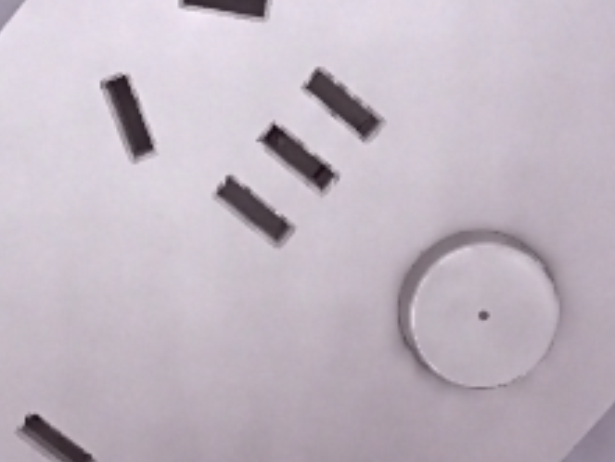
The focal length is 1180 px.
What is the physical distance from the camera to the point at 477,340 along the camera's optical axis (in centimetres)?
11.0

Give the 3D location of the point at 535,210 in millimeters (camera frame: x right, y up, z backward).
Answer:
(21, 2, -110)

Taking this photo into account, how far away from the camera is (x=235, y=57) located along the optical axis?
10.5 centimetres

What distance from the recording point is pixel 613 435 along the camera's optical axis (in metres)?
0.148

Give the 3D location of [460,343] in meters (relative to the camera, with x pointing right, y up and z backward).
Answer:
(0.014, -0.010, -0.110)

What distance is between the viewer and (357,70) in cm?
10.6

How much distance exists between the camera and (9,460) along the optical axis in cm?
11.1

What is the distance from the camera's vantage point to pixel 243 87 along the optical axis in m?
0.106

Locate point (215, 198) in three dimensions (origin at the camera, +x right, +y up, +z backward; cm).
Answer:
(-0.8, 0.3, -10.8)

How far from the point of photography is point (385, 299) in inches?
4.36

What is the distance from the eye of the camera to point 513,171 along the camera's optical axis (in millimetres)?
109

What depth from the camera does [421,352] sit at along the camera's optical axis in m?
0.109
